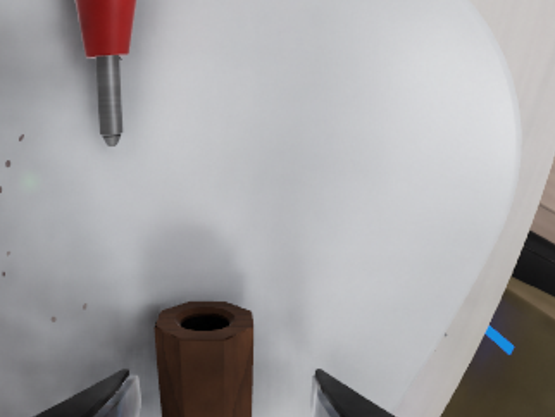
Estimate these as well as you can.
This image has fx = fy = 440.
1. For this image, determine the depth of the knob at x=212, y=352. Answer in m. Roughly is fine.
0.08 m
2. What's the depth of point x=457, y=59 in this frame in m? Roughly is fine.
0.09 m
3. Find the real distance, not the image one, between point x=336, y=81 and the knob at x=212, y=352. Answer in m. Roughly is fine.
0.06 m
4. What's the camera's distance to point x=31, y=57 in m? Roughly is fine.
0.09 m
